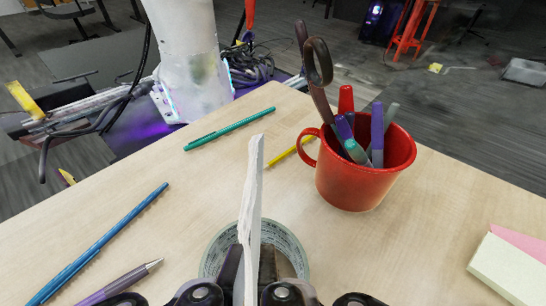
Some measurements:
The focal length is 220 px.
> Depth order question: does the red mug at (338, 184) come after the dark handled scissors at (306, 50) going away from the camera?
Yes
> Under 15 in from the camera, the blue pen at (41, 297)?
Yes
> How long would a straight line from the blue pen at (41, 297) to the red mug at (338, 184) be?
11.0 in
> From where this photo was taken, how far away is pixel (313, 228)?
9.4 in
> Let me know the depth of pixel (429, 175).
11.5 in
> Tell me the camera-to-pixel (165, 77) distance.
16.9 in
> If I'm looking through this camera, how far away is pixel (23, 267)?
8.0 in
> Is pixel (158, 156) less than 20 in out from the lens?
Yes
